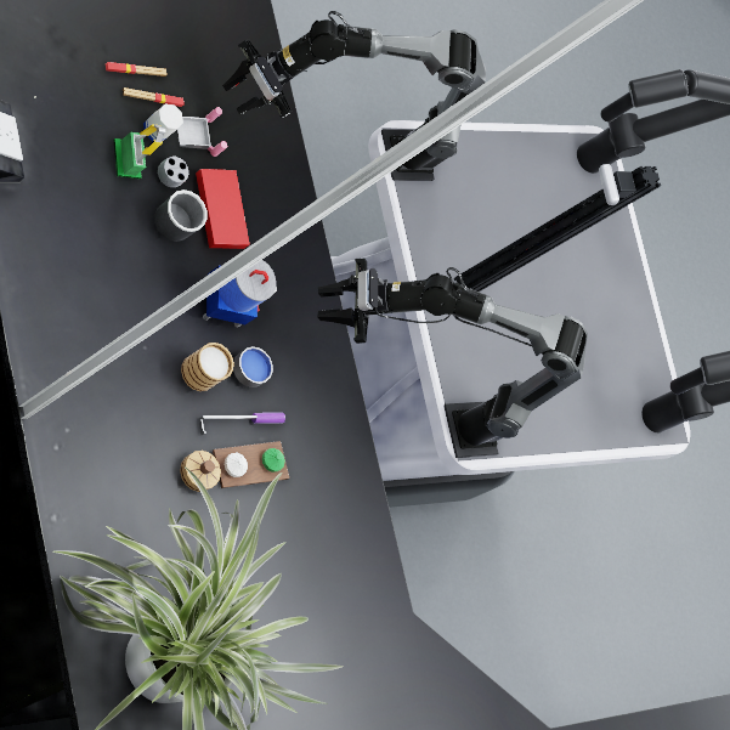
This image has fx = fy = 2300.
Q: How far does the stove near (227,304) lie from the point of view of this shot?
A: About 431 centimeters
Q: The ash pan near (193,134) vs the green potted plant near (210,646): is the first one farther from the camera?
A: Yes
Q: Can you tell how far the red rectangular block near (213,191) is from the camera?
A: About 443 centimeters
